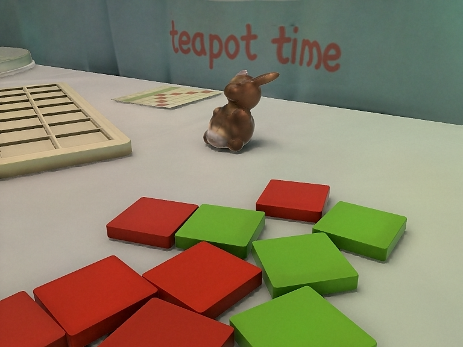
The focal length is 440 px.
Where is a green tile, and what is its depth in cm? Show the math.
Location: (374, 224)
Opposite edges: (322, 217), (398, 240)
Apparent size = sqrt((398 - 322)^2 + (240 - 217)^2) = 79 px
Actual size: about 2.6 cm
Depth = focal length * actual size / apparent size = 440 * 2.6 / 79 = 14.5 cm
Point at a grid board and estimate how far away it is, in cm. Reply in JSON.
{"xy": [50, 138], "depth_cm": 24.6}
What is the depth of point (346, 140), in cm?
25.6
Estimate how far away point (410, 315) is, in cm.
11.6
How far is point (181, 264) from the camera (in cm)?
13.1
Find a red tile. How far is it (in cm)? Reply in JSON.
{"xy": [220, 276], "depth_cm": 12.5}
